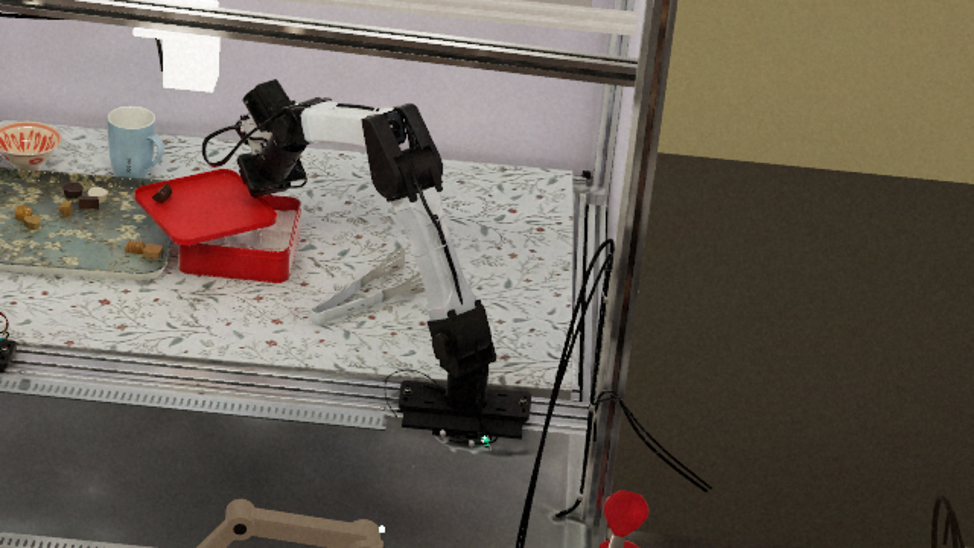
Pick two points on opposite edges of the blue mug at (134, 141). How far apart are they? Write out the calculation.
Actual size ≈ 9.4 cm
Edges: (108, 143), (161, 140)
Size in the image = √((161 − 108)² + (143 − 140)²) = 53 px
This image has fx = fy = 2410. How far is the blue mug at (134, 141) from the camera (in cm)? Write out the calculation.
Depth = focal length × actual size ÷ size in the image = 2410 × 9.4 ÷ 53 = 427.4 cm
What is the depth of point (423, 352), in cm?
382.1
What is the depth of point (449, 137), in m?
4.370
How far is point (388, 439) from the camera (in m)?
3.616
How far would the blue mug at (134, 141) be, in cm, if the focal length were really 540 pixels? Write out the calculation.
Depth = focal length × actual size ÷ size in the image = 540 × 9.4 ÷ 53 = 95.8 cm
